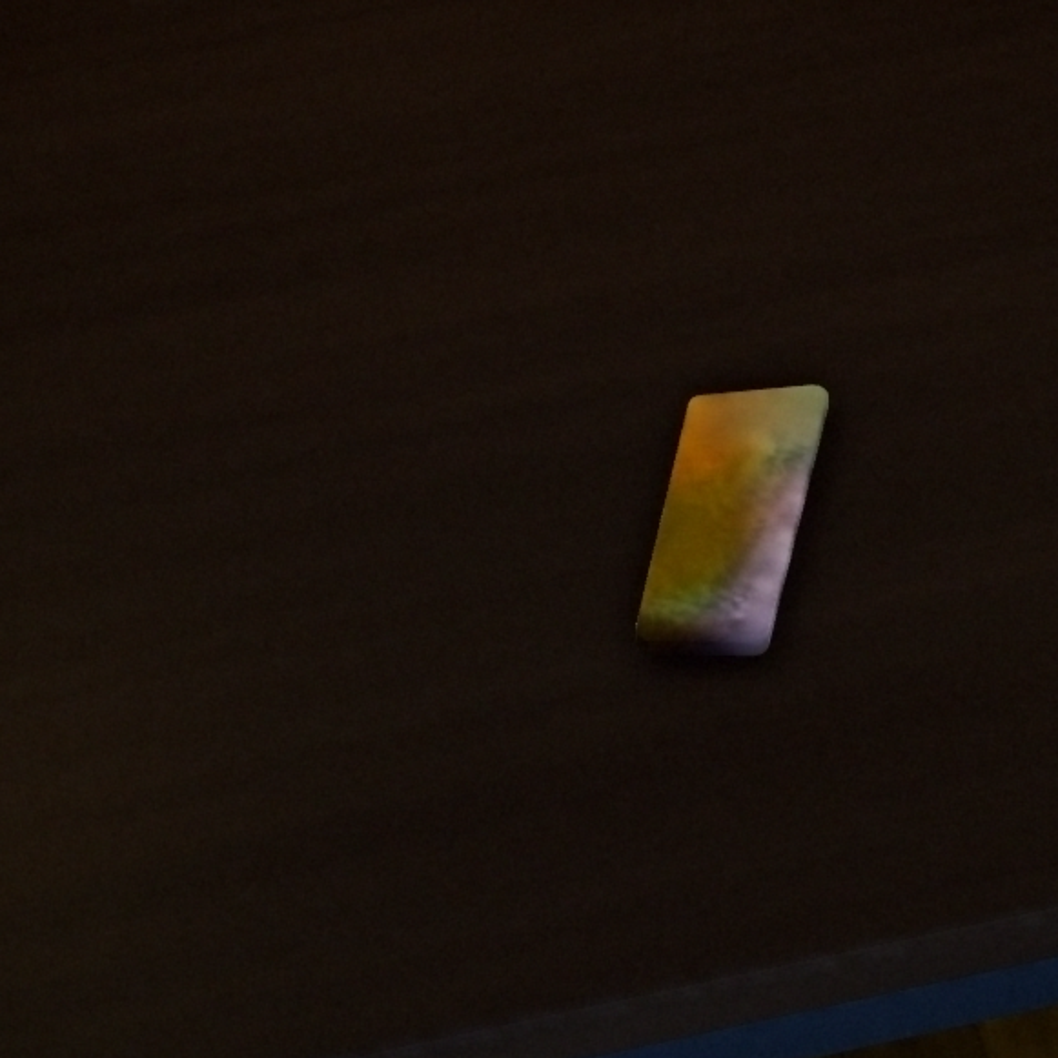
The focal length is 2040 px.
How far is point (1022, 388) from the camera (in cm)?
54.5
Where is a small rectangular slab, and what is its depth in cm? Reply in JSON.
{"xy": [701, 585], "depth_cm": 49.4}
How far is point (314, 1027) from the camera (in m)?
0.430
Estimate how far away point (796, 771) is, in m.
0.468
